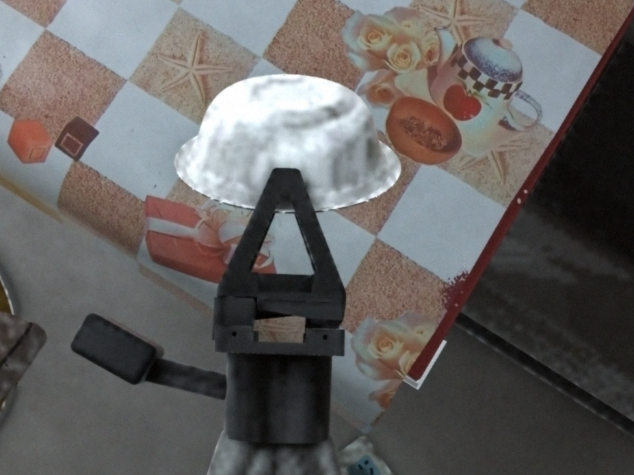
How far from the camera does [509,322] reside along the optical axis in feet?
3.437

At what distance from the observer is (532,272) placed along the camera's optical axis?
1043 millimetres

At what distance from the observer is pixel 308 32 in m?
0.692

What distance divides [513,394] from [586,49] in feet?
2.024

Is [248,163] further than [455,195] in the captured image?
No

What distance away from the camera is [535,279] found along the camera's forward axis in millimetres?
1042

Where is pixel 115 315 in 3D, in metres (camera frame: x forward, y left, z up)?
(1.211, 0.246, -0.095)

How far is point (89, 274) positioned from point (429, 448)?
1.531 feet

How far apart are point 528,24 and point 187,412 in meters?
0.692

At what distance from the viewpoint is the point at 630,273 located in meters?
1.046

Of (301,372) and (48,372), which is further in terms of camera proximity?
(48,372)

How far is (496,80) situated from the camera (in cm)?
69.0

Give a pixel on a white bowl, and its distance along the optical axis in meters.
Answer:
(332, 161), 0.553 meters

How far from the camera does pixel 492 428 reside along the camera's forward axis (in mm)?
1210

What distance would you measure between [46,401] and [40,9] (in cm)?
63.9

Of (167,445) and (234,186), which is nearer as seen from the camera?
(234,186)

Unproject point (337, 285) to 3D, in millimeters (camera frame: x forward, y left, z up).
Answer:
(518, -11, -25)

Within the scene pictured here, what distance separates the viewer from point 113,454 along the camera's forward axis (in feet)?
3.917
